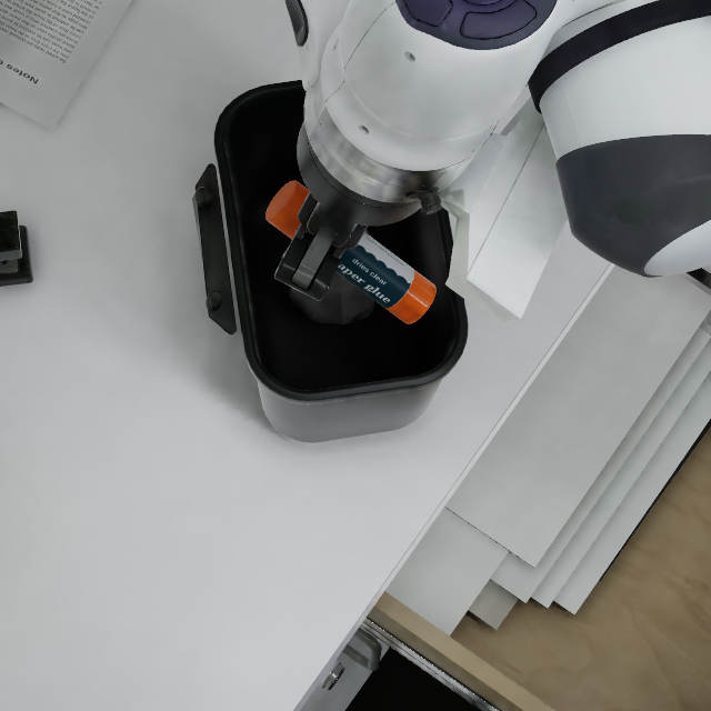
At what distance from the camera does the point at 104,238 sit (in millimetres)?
1722

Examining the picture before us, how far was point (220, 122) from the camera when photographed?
5.143ft

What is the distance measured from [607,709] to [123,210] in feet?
1.52

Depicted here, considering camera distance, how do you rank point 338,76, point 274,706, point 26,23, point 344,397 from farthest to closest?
1. point 26,23
2. point 274,706
3. point 344,397
4. point 338,76

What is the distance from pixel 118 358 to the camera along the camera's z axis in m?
1.70

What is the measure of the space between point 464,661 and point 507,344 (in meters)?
0.20

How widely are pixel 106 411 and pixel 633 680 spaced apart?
0.41 m

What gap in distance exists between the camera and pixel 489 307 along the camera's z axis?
4.325ft

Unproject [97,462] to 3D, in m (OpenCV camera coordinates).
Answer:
(-0.161, 0.067, 1.683)

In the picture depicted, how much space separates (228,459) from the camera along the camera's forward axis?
168.6 cm

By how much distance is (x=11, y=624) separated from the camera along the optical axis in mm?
1656

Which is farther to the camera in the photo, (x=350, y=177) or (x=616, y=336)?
(x=616, y=336)

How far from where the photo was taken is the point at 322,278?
4.533 ft

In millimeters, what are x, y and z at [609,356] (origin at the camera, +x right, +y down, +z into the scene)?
(172, 0, 1840)

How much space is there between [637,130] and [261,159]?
1.642 ft

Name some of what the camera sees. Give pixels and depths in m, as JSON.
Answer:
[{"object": "glue stick", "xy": [400, 297], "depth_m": 1.491}]

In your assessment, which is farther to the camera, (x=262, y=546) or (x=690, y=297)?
(x=690, y=297)

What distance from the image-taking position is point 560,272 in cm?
172.2
